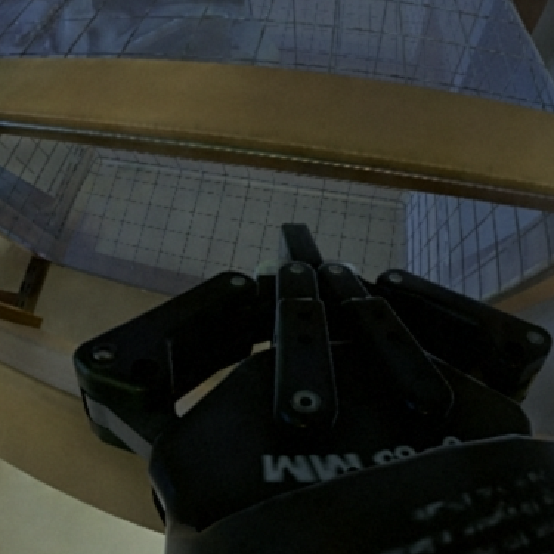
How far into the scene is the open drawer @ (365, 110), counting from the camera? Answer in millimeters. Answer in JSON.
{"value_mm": 133}
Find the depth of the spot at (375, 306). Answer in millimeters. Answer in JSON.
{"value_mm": 107}
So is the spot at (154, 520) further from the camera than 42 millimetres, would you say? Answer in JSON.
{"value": true}
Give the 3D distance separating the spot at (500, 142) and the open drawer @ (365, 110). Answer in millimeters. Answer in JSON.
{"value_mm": 51}
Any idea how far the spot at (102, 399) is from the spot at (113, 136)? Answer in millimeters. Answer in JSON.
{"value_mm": 101}
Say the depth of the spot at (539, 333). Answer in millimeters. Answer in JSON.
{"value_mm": 103}
